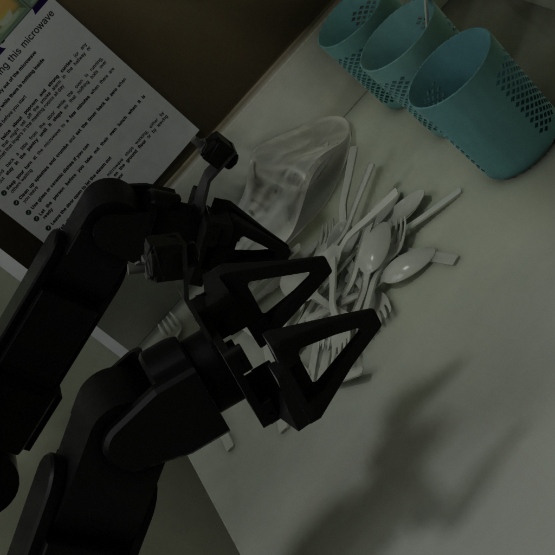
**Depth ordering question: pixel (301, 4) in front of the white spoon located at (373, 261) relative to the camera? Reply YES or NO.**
NO

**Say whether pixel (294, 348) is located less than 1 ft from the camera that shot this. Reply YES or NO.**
NO

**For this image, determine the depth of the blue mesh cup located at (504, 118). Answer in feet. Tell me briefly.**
Depth: 3.8 ft.

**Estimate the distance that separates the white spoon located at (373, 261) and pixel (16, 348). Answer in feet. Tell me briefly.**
Looks like 1.2 ft.

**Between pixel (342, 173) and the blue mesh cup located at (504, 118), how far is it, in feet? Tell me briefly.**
roughly 1.0 ft

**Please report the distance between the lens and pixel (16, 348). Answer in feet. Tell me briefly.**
Maybe 4.4 ft.

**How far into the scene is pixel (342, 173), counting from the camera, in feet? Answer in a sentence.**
Its depth is about 4.8 ft.

